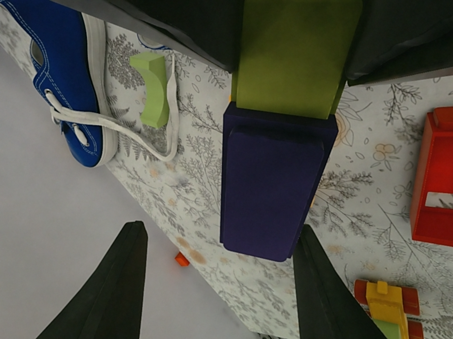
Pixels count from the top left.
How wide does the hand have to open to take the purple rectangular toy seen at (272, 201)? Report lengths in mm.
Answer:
32 millimeters.
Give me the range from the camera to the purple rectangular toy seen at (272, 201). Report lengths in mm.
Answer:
80 millimeters.
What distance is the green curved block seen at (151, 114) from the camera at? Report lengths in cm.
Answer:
28.2 centimeters.
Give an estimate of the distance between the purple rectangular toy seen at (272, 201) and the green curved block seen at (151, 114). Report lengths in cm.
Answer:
23.8 centimeters.
